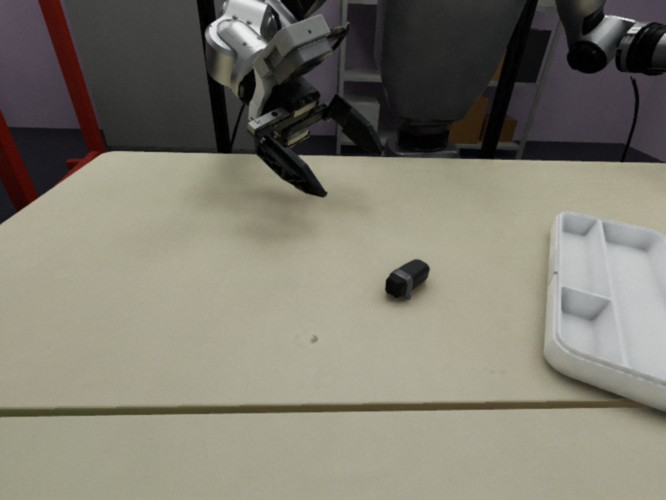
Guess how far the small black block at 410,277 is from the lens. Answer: about 0.265m
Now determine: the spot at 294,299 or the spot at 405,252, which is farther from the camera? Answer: the spot at 405,252
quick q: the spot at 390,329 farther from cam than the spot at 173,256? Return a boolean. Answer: false
